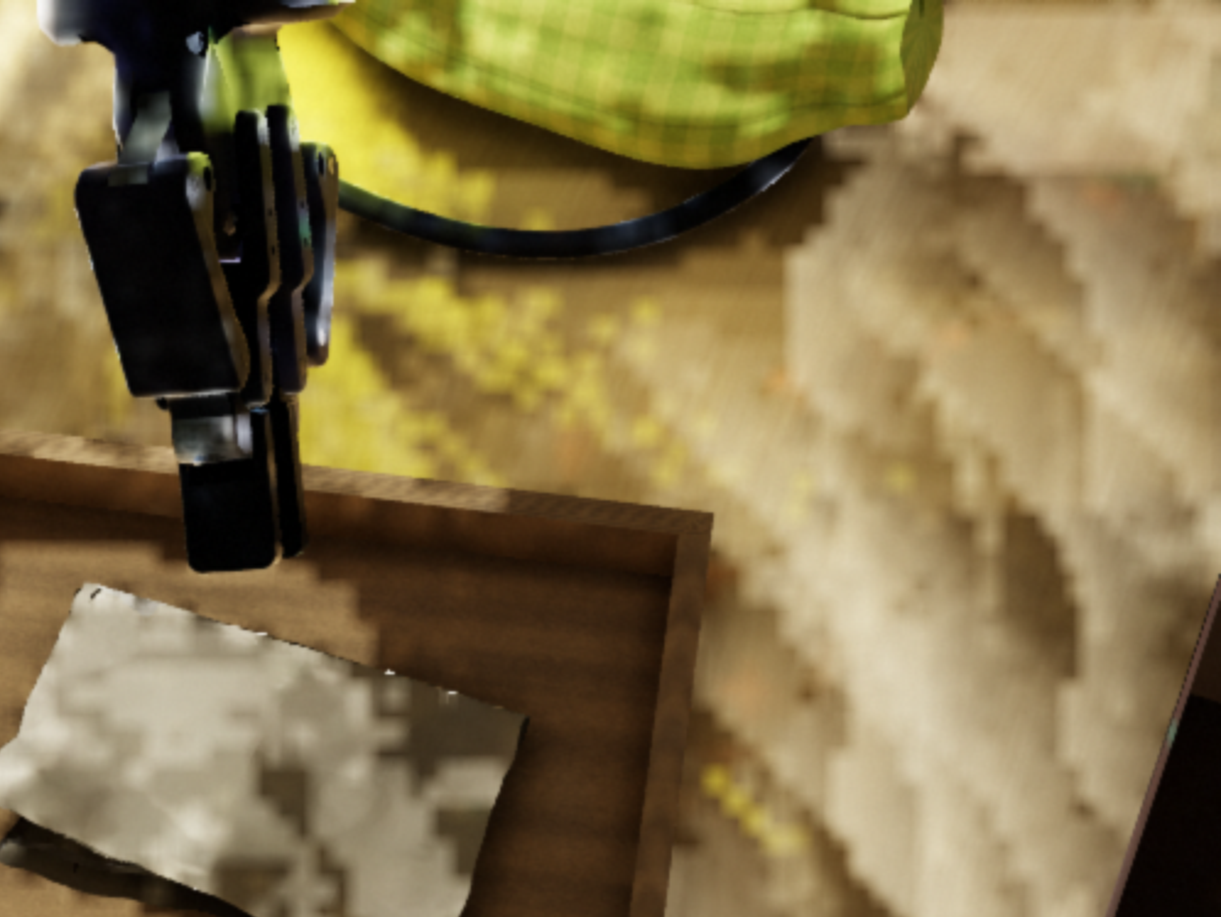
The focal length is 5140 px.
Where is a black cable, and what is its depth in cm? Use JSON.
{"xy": [440, 229], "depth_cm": 133.5}
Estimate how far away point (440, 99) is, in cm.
137.4
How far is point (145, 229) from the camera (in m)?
1.159
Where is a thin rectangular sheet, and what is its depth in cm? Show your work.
Location: (307, 780)
Endpoints: (22, 718), (477, 852)
Size in pixels = sqrt((477 - 22)^2 + (852 - 718)^2) = 474 px
Real size: about 11.6 cm
Depth = focal length * real size / size in pixels = 5140 * 11.6 / 474 = 125.8 cm
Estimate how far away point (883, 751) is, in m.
1.248
